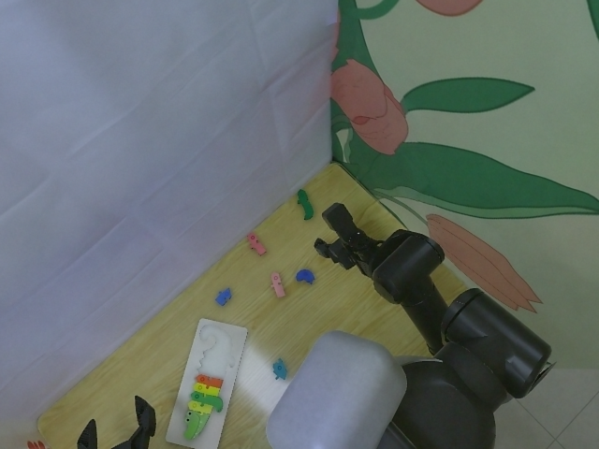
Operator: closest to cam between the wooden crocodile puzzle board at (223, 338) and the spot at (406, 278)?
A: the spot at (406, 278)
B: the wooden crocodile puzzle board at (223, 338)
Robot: A
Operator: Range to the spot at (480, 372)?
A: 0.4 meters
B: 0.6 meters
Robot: B
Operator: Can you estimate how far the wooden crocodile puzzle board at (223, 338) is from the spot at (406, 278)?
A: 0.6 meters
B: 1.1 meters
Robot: A
